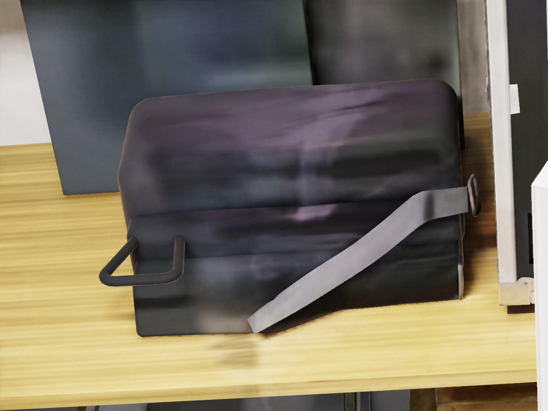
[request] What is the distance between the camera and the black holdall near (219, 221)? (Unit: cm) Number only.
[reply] 236
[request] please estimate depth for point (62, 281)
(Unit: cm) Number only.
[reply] 248
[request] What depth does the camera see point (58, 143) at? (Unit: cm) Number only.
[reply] 259
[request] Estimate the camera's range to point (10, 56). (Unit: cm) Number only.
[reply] 271
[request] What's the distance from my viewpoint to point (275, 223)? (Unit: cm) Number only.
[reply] 235
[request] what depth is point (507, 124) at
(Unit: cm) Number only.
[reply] 212
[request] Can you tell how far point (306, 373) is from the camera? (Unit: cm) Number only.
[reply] 227
